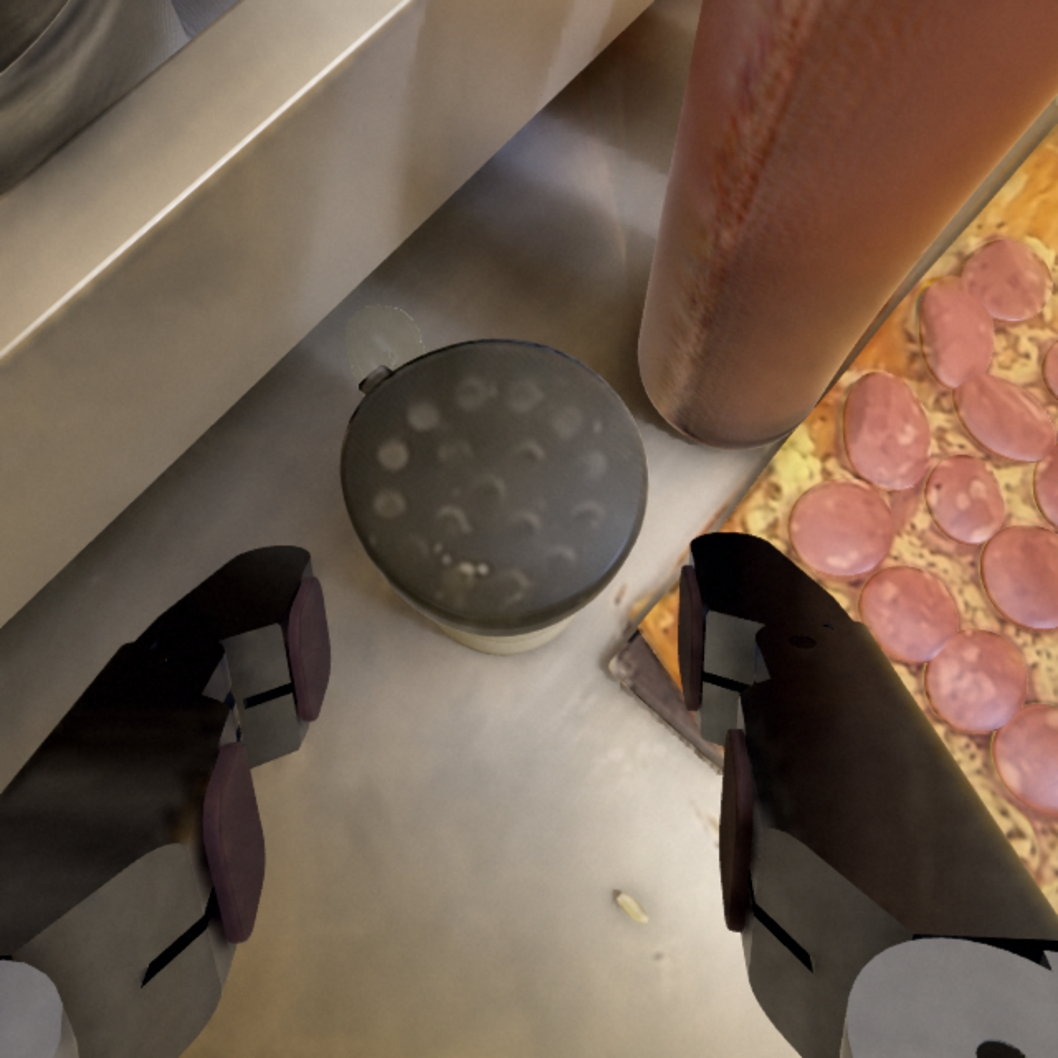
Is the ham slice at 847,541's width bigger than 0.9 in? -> yep
